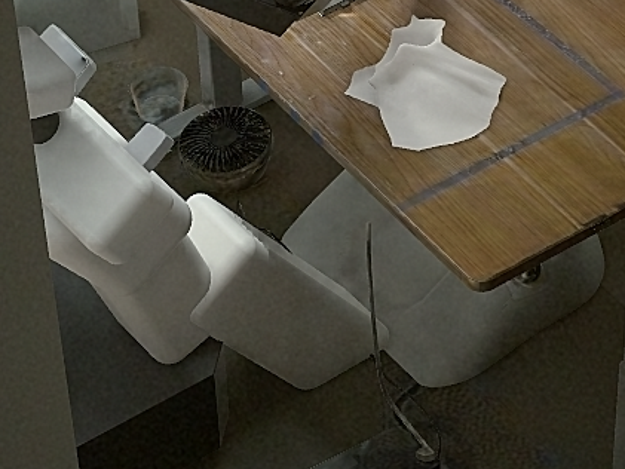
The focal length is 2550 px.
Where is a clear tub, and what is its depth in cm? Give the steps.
Location: (167, 100)
Endpoints: (135, 103), (186, 81)
Apparent size = √((186 - 135)² + (103 - 81)²) = 56 px
Actual size ≈ 12.9 cm
Depth = focal length · actual size / apparent size = 2550 · 12.9 / 56 = 587.4 cm
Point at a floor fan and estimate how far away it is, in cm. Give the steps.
Location: (213, 134)
Endpoints: (177, 149), (272, 149)
Apparent size = 272 - 177 = 95 px
Actual size ≈ 21.2 cm
Depth = focal length · actual size / apparent size = 2550 · 21.2 / 95 = 569.1 cm
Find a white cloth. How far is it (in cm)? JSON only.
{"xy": [420, 103], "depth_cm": 440.6}
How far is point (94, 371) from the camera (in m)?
4.771
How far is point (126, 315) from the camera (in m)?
4.647
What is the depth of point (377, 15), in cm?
463.1
